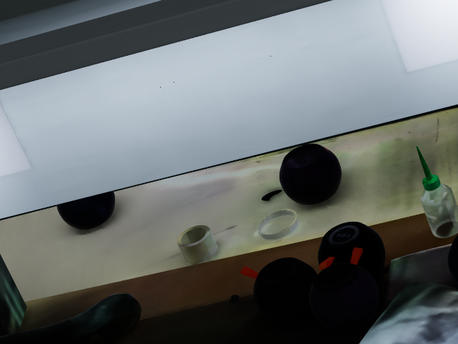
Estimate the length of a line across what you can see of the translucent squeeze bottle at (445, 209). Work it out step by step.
Real size ≈ 6.6 cm
Endpoints: (426, 217), (457, 205)
Size in the image = √((457 − 426)² + (217 − 205)²) = 33 px
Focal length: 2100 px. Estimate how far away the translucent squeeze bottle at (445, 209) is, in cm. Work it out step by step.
Depth = focal length × real size / size in the image = 2100 × 6.6 / 33 = 420.0 cm
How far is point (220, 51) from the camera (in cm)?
331.6
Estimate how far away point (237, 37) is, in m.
3.298
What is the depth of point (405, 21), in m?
3.244
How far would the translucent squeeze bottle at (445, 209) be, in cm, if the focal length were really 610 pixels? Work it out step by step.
Depth = focal length × real size / size in the image = 610 × 6.6 / 33 = 122.0 cm
